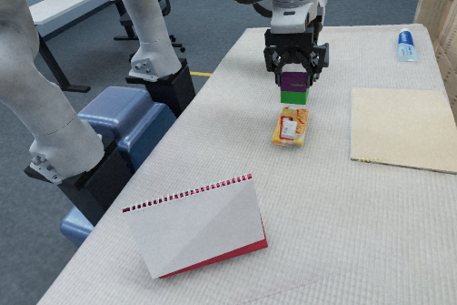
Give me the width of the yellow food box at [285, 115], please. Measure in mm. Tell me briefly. About 73 millimeters across.
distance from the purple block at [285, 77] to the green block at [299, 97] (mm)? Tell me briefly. Looks like 65 millimeters.
